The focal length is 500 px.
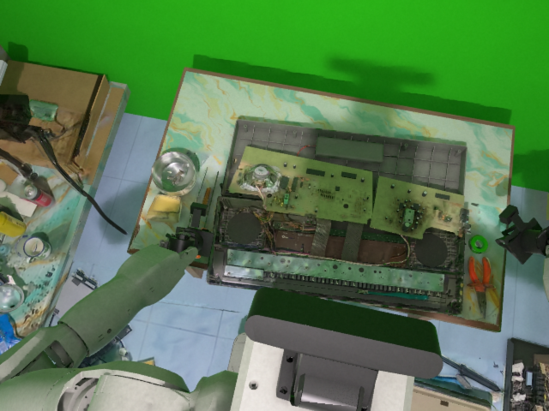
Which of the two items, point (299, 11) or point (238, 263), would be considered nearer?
point (238, 263)

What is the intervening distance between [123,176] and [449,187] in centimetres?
155.1

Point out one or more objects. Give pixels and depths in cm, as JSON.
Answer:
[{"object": "silver metal bowl", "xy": [160, 177], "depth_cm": 149.1}, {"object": "large green circuit board", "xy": [328, 183], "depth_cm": 142.3}, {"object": "pale yellow block", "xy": [168, 211], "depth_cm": 142.8}]

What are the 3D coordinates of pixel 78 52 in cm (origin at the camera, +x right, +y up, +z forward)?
(-79.7, 62.3, 203.3)

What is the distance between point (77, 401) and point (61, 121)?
1.62 m

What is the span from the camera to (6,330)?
185.4 centimetres

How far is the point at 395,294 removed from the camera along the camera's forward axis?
1.36m

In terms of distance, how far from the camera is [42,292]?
6.323 feet

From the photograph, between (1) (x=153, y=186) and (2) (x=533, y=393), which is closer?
(1) (x=153, y=186)

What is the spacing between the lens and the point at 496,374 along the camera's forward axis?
209.9 cm

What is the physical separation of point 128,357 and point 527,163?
1892 mm

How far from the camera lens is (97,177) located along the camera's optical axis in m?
2.10

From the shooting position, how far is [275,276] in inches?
54.79

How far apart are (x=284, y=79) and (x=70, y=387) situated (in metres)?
1.46

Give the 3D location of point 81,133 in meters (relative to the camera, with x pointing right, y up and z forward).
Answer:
(-0.784, 0.294, 2.026)

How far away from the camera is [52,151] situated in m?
1.95

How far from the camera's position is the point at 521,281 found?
7.267 feet

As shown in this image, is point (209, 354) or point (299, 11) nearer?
point (299, 11)
